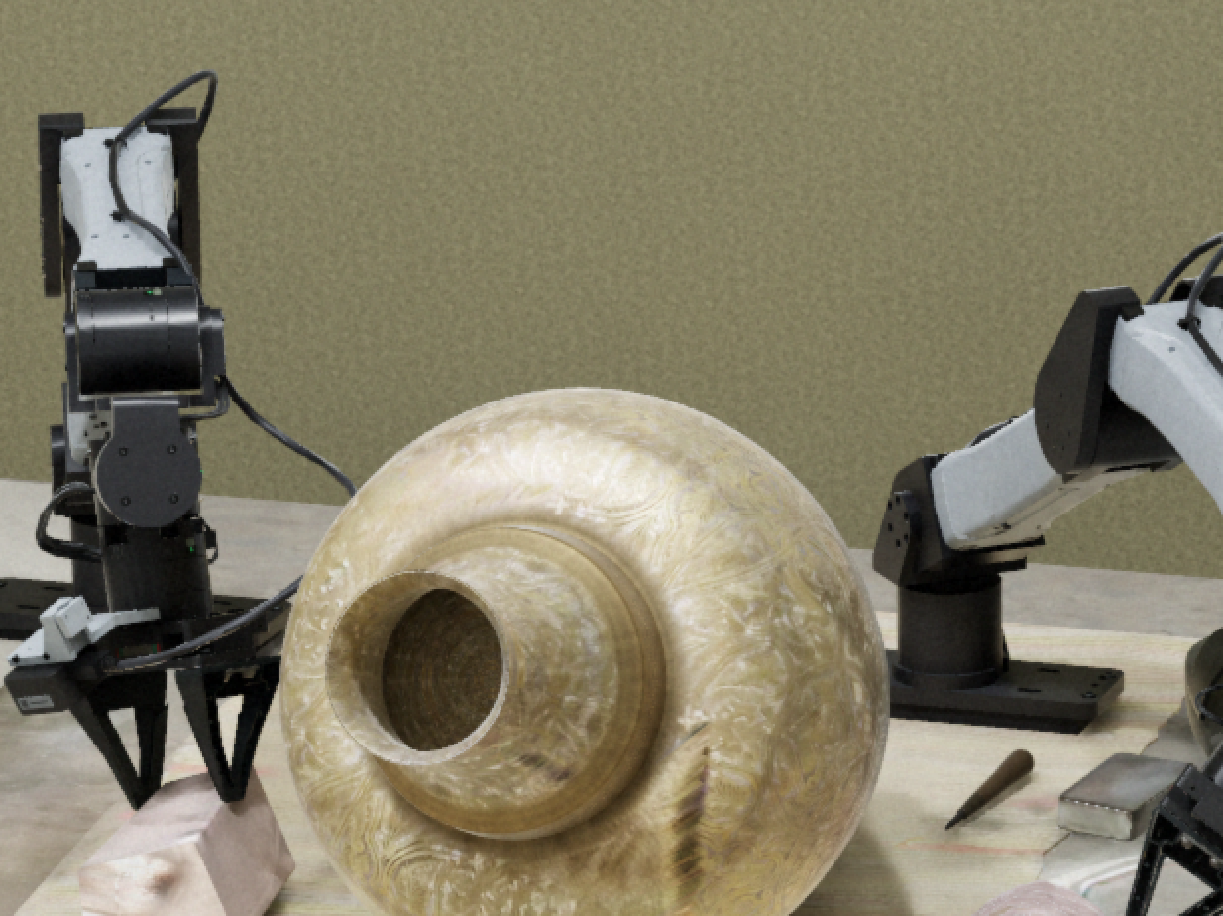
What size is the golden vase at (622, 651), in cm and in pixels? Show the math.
True size ≈ 31.7 cm
Endpoints: (366, 908), (796, 478)
Size in the image = √((796 − 366)² + (908 − 478)²) = 608 px
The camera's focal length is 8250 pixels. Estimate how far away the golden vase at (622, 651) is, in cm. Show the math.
Depth = focal length × true size / size in the image = 8250 × 31.7 / 608 = 430.1 cm
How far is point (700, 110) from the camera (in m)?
5.175
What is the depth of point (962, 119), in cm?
512.2
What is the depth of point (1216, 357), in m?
4.477
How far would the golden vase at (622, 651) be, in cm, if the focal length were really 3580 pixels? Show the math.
Depth = focal length × true size / size in the image = 3580 × 31.7 / 608 = 186.7 cm
